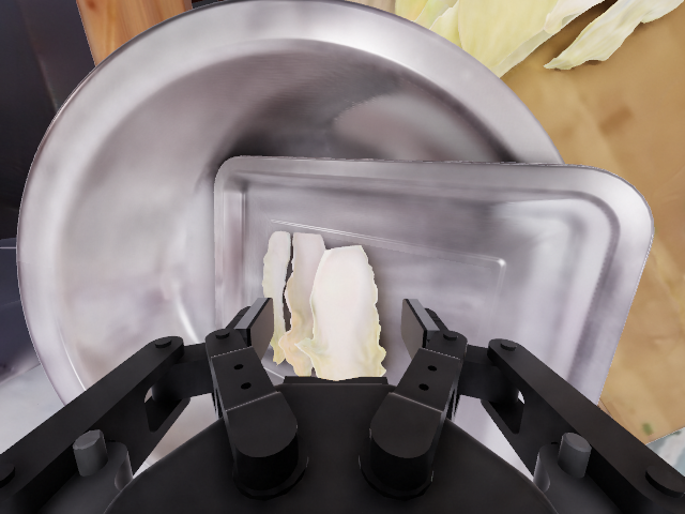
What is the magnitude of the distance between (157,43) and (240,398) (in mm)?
183

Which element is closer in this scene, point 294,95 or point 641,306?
point 294,95

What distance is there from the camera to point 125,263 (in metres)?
0.24

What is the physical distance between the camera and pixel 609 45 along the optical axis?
0.19 meters

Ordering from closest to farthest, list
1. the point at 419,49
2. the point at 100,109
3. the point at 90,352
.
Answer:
the point at 419,49 → the point at 100,109 → the point at 90,352

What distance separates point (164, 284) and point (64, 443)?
240 mm

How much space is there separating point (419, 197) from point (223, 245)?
176mm

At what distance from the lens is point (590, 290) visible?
0.13 meters

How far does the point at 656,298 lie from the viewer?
0.23 meters

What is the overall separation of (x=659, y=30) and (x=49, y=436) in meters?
0.36

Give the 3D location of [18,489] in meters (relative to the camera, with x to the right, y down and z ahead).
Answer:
(-0.058, 0.042, 0.051)

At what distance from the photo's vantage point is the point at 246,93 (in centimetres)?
18.5

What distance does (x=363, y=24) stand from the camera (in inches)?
5.45

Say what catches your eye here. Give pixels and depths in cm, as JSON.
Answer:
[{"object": "loose yellow cabbage leaf", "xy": [563, 5], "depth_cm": 17.6}]

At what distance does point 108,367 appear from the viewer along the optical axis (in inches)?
8.83

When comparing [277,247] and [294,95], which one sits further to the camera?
[277,247]

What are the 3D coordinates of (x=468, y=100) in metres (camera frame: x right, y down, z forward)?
(0.063, -0.079, 0.142)

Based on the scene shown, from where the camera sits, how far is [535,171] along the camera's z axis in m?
0.13
